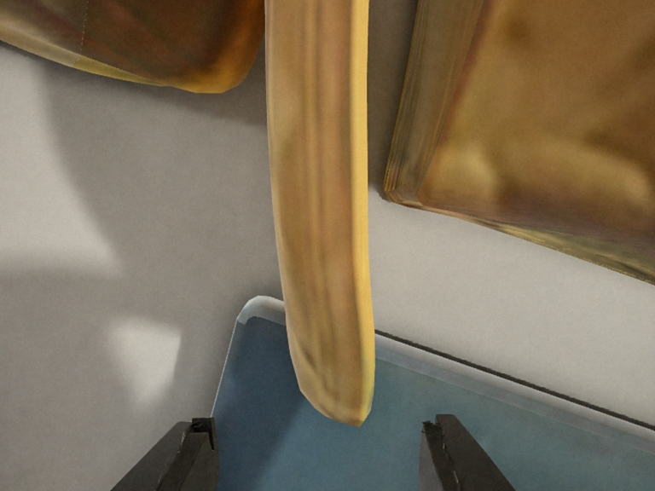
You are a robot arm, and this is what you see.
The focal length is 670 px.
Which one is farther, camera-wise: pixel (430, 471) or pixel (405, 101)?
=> It would be pixel (405, 101).
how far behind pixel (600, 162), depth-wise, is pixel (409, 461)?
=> That's about 4.7 cm.
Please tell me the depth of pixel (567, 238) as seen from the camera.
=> It's roughly 13.7 cm from the lens.
